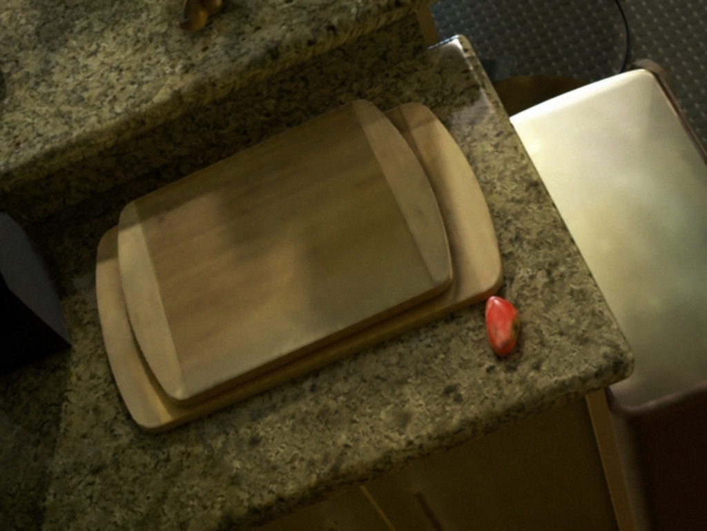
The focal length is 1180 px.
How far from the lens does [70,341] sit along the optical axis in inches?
53.49

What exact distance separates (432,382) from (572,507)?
419 mm

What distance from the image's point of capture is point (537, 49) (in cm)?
251.9

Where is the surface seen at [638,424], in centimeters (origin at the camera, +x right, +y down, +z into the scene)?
(32.8, 18.2, 135.2)

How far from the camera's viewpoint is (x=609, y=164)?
59.73 inches

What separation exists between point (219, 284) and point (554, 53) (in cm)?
140.8

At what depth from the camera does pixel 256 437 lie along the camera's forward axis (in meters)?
1.230

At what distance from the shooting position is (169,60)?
139.1cm

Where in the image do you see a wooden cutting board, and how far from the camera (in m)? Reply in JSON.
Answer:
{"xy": [217, 285], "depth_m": 1.304}

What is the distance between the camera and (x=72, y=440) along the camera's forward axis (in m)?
1.290

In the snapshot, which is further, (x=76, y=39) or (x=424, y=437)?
(x=76, y=39)

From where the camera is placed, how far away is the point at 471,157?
52.86 inches

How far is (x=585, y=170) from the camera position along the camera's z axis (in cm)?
152.3

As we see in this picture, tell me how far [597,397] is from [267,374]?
35.7 cm

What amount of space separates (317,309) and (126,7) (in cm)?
48.7

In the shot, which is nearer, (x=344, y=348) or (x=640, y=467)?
(x=344, y=348)

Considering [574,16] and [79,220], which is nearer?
[79,220]

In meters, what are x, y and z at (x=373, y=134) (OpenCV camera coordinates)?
(0.023, -0.151, 1.356)
